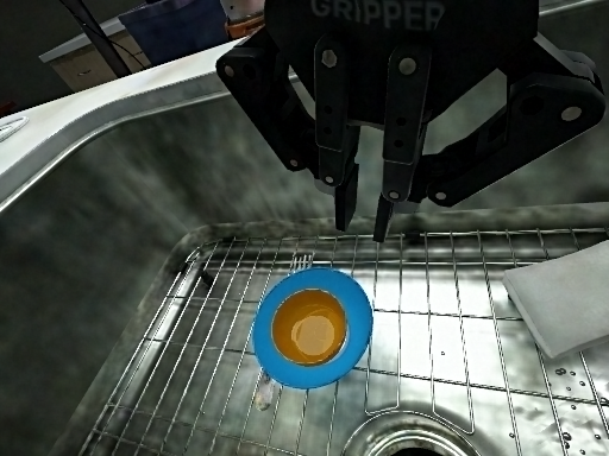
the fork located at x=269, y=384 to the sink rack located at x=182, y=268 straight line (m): 0.234
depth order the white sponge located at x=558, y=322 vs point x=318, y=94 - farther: white sponge located at x=558, y=322
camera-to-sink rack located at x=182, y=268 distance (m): 0.441
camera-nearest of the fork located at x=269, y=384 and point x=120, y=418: fork located at x=269, y=384
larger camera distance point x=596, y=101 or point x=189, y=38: point x=189, y=38
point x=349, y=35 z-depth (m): 0.094
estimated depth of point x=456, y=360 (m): 0.281
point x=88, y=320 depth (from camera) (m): 0.345
